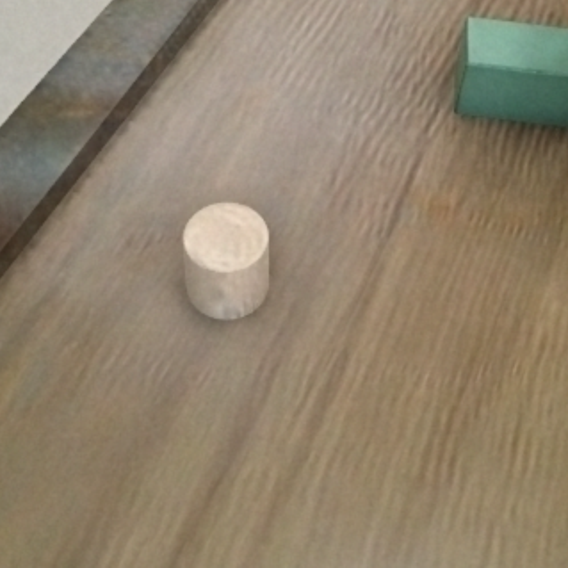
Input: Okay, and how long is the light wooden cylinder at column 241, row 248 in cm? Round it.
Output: around 4 centimeters
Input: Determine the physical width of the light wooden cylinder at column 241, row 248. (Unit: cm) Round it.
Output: Looks like 3 centimeters.
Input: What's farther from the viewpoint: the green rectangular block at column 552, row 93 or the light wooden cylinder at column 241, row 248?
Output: I'd go with the green rectangular block.
